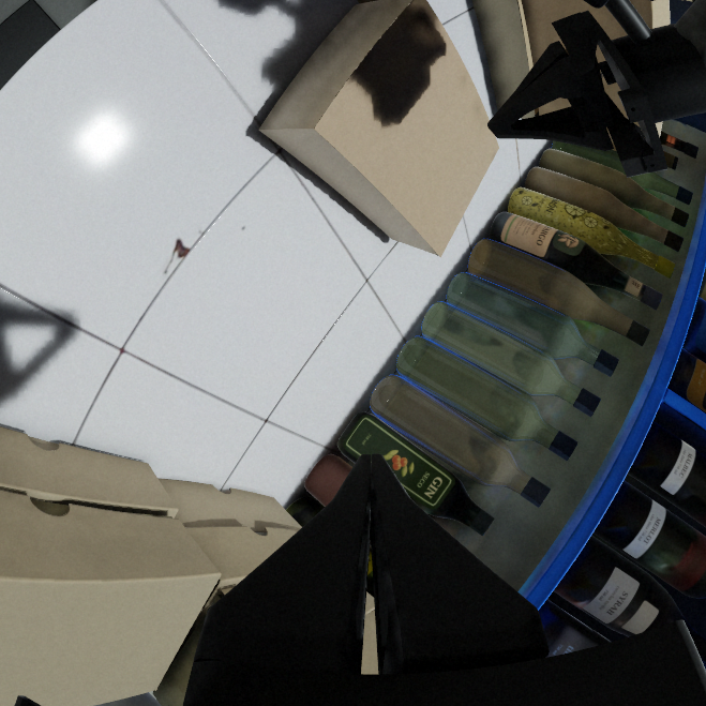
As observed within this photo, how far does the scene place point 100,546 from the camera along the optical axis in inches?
6.61

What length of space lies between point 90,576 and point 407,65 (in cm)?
39.3

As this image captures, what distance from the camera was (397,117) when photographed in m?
0.260

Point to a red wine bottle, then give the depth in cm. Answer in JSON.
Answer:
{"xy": [670, 536], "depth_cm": 28.9}

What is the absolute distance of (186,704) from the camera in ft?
0.087

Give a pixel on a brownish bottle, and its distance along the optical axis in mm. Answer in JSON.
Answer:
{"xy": [469, 459], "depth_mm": 468}

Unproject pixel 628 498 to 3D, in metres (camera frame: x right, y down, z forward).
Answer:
(0.318, 0.157, 0.333)

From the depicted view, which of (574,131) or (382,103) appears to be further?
(382,103)

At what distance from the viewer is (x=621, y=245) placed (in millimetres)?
518

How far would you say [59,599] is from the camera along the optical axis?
12.3cm

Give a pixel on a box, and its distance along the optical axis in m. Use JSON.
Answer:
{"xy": [44, 588], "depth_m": 0.115}

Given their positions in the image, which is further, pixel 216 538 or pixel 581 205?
pixel 581 205

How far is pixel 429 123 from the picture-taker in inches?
11.22

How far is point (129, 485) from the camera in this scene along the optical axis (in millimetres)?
252

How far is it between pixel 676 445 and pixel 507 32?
55.1 centimetres

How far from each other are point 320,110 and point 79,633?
35.7 cm

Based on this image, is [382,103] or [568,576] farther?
[568,576]

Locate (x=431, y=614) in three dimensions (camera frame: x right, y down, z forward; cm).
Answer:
(1.0, 3.3, 3.9)

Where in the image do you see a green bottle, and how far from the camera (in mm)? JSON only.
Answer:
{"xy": [489, 409], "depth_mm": 483}

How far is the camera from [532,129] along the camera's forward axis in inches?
7.94
